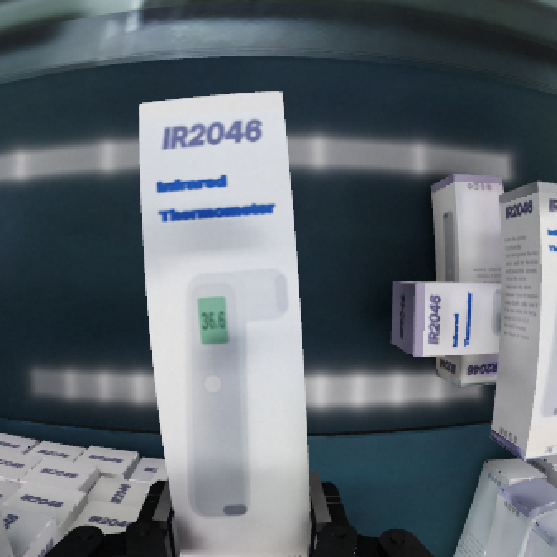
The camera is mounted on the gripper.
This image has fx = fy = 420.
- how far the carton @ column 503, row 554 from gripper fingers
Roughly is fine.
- 28 centimeters.
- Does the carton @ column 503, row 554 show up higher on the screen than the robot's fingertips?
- No.
